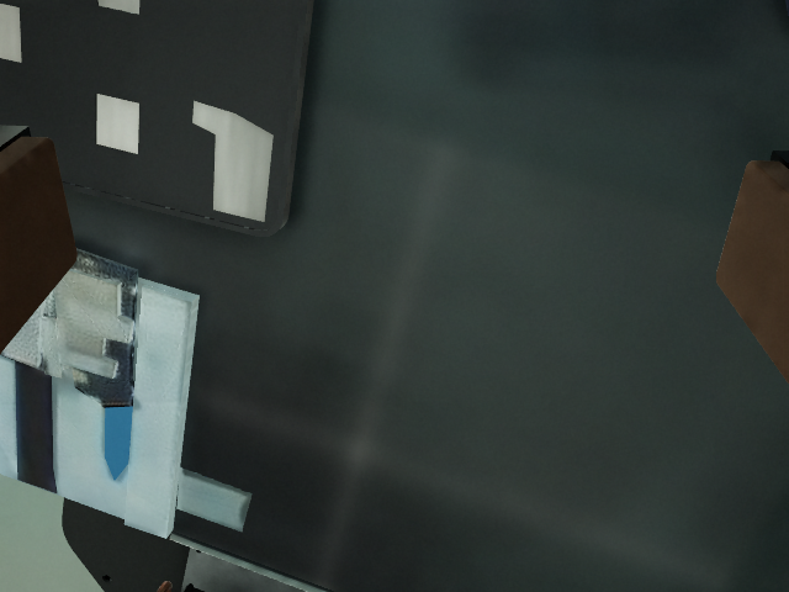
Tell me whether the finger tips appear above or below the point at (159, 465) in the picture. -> Above
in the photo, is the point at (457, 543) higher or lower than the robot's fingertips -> Lower
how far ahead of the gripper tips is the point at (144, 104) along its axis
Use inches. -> Roughly 6.2 in
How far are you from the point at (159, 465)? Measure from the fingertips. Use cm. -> Roughly 24.7 cm
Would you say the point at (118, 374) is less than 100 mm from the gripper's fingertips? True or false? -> False
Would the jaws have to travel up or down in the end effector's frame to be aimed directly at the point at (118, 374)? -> Down
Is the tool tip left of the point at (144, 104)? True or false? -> False
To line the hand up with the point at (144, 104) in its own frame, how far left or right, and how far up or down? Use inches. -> Left 3.3 in and down 1.3 in
